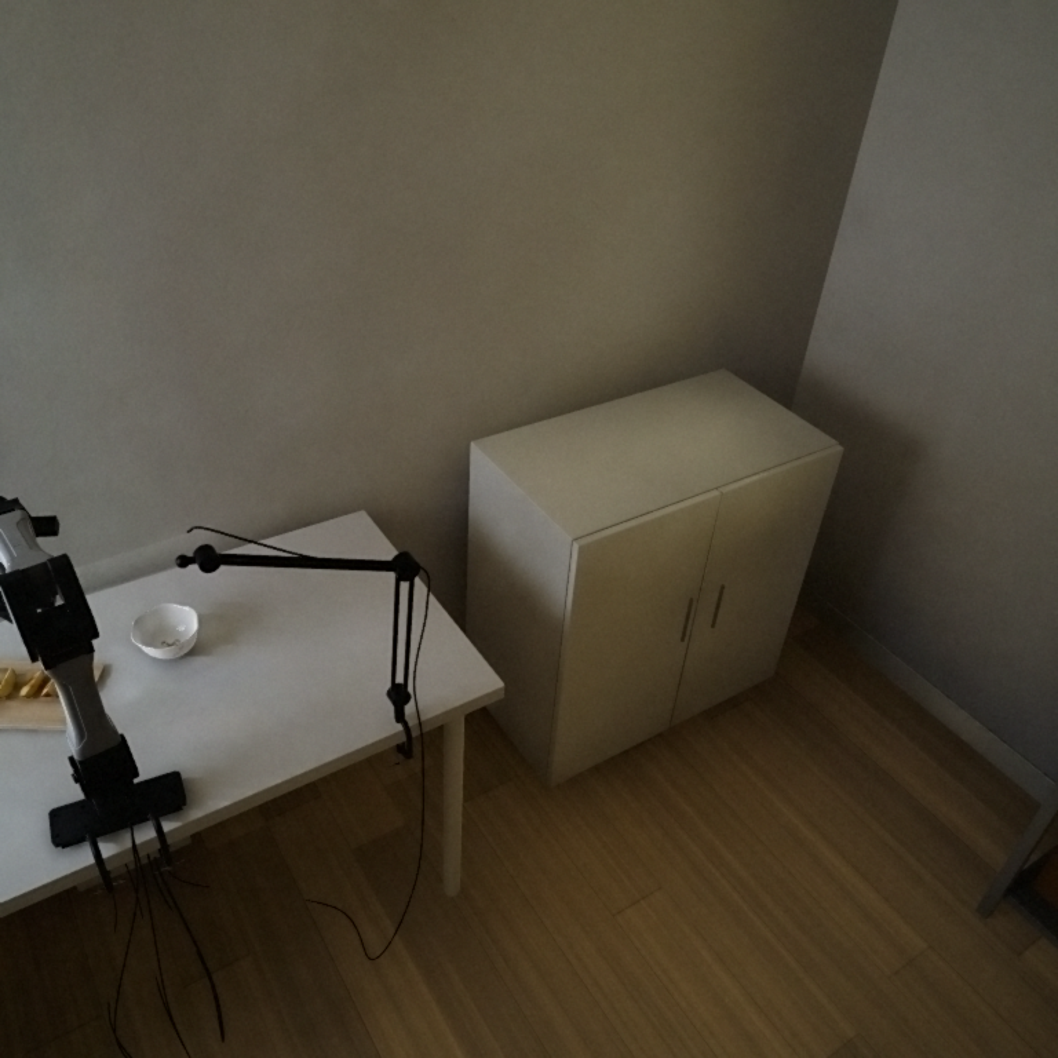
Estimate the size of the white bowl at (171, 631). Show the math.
Physical size: about 11.4 cm
Edge pixels: (132, 630), (196, 630)
Apparent size = 196 - 132 = 64 px
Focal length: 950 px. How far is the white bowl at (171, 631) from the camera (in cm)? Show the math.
Depth = focal length * physical size / apparent size = 950 * 11.4 / 64 = 169.2 cm
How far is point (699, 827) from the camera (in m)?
2.436
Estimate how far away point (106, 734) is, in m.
1.412
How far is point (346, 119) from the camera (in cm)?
168.1
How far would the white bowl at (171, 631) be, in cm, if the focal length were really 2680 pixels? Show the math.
Depth = focal length * physical size / apparent size = 2680 * 11.4 / 64 = 477.4 cm
